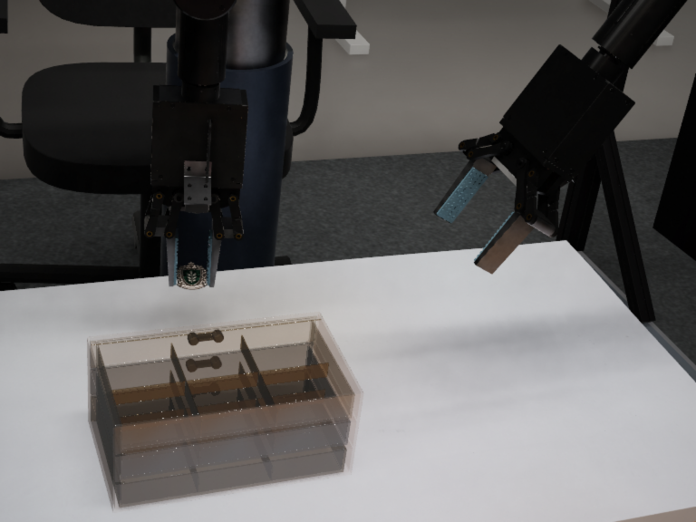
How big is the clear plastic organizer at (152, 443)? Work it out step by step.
Physical size ≈ 25.5 cm
Edges: (89, 426), (358, 384)
Size in the image = sqrt((358 - 89)^2 + (426 - 384)^2) = 272 px
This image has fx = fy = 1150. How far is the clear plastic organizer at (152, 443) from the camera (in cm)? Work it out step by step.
Depth = focal length * physical size / size in the image = 1150 * 25.5 / 272 = 107.8 cm
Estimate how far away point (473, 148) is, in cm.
113.8
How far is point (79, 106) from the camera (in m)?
2.098
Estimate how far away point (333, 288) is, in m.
1.398
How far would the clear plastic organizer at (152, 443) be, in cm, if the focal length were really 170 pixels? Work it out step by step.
Depth = focal length * physical size / size in the image = 170 * 25.5 / 272 = 15.9 cm
